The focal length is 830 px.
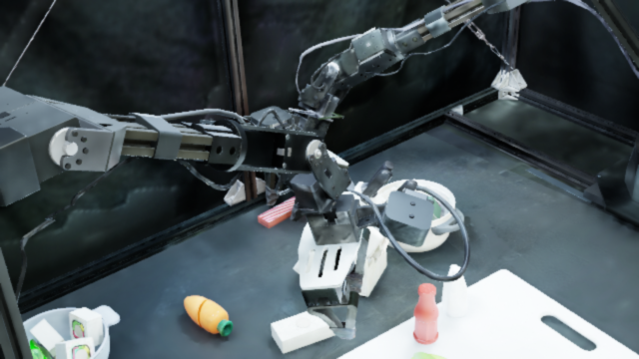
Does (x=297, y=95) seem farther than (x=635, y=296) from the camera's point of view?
Yes

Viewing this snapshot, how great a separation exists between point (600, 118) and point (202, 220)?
71.7 centimetres

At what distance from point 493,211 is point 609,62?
0.384m

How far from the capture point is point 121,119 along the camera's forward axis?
0.641m

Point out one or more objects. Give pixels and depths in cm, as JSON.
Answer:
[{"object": "red striped block", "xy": [281, 213], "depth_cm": 124.4}, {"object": "red bottle", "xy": [422, 308], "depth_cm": 97.2}, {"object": "white bottle", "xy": [457, 310], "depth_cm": 102.5}, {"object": "orange carrot", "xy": [209, 318], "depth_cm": 102.0}]

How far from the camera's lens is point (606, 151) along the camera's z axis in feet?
4.530

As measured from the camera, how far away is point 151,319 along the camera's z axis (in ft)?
3.504

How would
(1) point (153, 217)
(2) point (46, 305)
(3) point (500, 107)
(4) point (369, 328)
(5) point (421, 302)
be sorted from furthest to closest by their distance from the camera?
1. (3) point (500, 107)
2. (1) point (153, 217)
3. (2) point (46, 305)
4. (4) point (369, 328)
5. (5) point (421, 302)

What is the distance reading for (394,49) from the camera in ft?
3.794

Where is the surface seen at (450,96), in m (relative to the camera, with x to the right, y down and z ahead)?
(0.241, -0.153, 1.515)

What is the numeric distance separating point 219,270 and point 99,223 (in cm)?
17.7

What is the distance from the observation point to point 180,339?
103.3 centimetres

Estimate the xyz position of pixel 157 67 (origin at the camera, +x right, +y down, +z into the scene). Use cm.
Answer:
(-21.6, -15.0, 110.1)

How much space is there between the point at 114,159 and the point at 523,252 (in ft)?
2.367

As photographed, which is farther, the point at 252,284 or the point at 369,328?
the point at 252,284

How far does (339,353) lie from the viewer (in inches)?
39.28

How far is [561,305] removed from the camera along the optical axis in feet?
3.422

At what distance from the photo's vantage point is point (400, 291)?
1.092m
